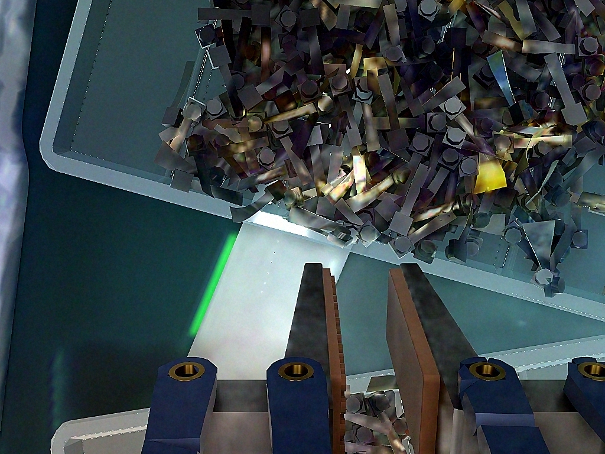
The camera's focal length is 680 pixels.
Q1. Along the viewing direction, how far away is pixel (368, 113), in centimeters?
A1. 26.1 centimeters.

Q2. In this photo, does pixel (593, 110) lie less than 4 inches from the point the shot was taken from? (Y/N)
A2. N.

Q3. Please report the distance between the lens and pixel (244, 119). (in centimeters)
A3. 27.4 centimeters.

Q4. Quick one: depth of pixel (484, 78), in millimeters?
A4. 262 millimeters.

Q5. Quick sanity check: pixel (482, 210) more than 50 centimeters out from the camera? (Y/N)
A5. N.

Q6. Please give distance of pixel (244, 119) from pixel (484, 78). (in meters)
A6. 0.095 meters.

